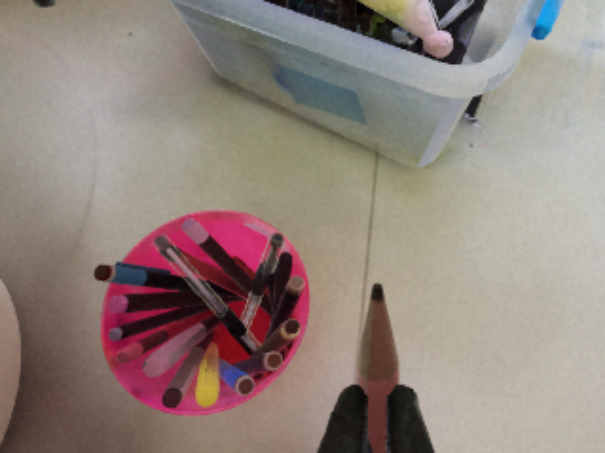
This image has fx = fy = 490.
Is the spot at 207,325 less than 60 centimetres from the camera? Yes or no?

Yes

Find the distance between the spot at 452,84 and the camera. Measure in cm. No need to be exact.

29 centimetres

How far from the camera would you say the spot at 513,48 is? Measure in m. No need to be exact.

0.28 metres

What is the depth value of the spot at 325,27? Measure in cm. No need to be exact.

31 centimetres

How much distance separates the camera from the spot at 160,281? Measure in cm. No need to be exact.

33 centimetres

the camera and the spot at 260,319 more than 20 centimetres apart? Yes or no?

Yes

